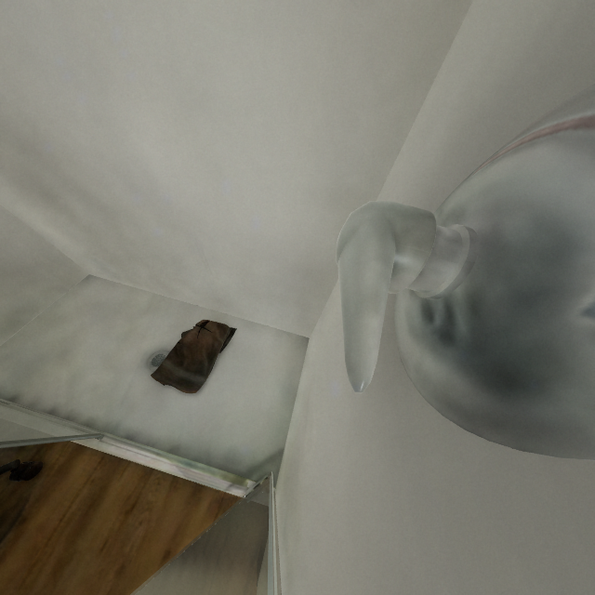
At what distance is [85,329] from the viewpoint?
40.46 inches

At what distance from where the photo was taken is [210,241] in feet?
2.240

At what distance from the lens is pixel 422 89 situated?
28.9 cm

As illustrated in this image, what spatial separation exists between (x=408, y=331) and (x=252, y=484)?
102.4 cm

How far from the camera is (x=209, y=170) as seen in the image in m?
0.474

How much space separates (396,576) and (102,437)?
47.51 inches

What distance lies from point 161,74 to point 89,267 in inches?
51.97

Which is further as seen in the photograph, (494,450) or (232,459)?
(232,459)

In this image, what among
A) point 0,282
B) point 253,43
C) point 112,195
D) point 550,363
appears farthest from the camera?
point 0,282

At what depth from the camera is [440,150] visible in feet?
0.664

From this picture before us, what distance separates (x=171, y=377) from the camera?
94.1 centimetres

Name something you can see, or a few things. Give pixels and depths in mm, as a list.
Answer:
- shower tray [112,379]: 914 mm
- brown cloth [205,338]: 1001 mm

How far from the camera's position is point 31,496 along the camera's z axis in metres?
0.685

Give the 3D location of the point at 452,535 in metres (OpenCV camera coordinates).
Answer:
(0.075, 0.116, 0.089)

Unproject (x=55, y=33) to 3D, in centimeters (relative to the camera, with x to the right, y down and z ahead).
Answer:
(-45.4, -49.4, 34.1)

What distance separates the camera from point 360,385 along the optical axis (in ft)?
0.204

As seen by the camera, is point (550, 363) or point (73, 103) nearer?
point (550, 363)

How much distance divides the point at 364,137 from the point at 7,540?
5.347 feet
